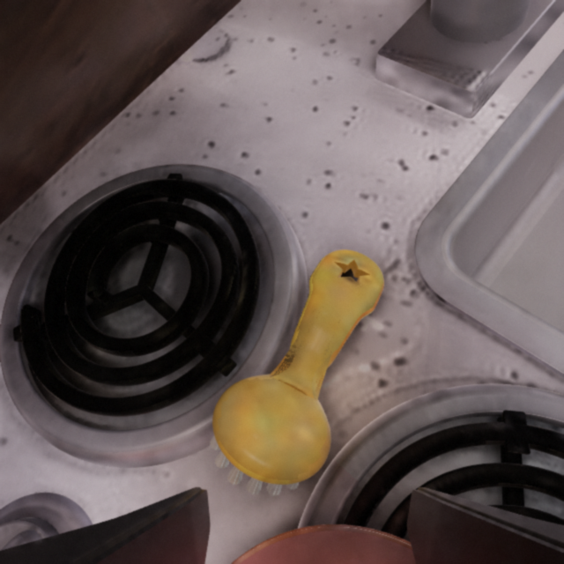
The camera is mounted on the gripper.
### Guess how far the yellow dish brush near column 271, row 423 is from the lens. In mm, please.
146 mm.

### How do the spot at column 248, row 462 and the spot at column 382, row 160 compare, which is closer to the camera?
The spot at column 248, row 462.

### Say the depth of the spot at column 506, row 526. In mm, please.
61 mm.

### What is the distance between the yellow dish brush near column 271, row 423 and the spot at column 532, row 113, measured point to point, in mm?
173 mm.

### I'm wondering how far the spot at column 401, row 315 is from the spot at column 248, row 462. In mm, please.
81 mm.

